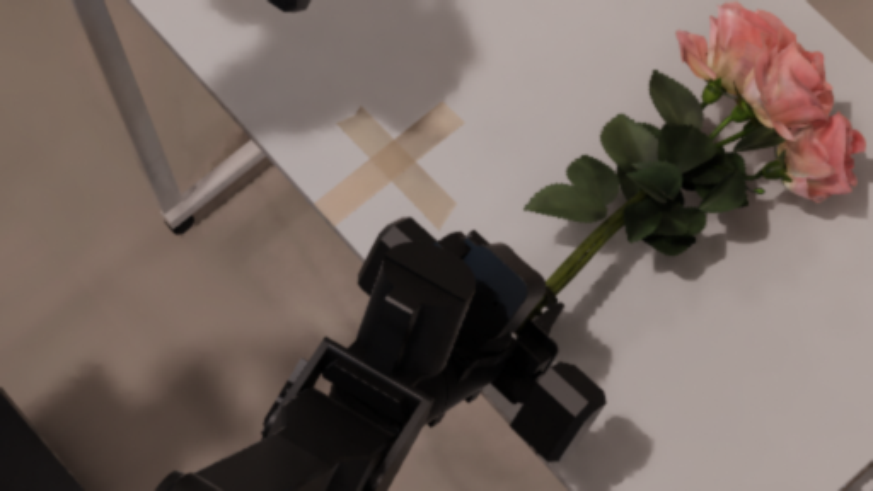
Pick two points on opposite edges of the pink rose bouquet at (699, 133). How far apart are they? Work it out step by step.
Actual size ≈ 22.5 cm
Opposite edges: (523, 209), (825, 80)
Apparent size = √((825 − 523)² + (209 − 80)²) = 328 px
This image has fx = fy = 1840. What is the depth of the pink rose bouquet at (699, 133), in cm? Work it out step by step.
Depth = focal length × actual size / apparent size = 1840 × 22.5 / 328 = 126.2 cm
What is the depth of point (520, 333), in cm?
121.0
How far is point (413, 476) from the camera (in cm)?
205.1
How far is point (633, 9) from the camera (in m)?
1.423
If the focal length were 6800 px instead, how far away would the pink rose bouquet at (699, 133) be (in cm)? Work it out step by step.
Depth = focal length × actual size / apparent size = 6800 × 22.5 / 328 = 466.5 cm
